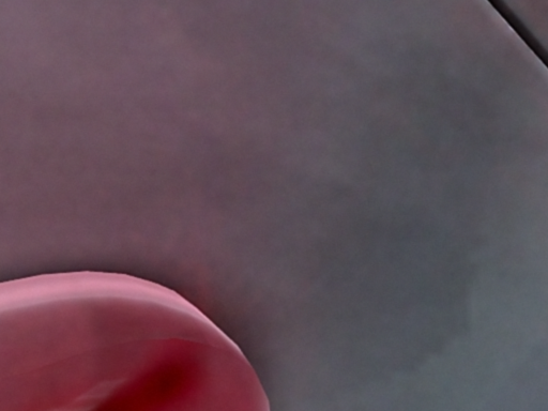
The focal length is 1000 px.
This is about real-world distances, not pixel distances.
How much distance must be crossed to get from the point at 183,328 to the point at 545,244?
0.373 ft

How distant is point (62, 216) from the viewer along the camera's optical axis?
0.21 m

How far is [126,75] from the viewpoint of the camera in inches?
8.11

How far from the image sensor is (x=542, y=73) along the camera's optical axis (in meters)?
0.25

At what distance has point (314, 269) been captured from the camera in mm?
245

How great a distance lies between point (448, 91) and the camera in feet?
0.79

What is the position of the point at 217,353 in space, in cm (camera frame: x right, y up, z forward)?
(-1.1, -3.0, 20.3)

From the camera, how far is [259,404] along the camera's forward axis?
0.21 m

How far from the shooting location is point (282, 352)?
25.1 cm

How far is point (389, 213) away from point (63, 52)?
0.300ft

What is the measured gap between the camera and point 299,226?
0.24 m

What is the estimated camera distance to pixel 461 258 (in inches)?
10.31

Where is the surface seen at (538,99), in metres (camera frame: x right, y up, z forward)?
(0.065, 0.027, 0.251)

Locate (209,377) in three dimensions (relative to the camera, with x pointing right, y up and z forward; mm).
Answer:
(-13, -34, 199)

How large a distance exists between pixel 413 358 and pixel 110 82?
4.53 inches
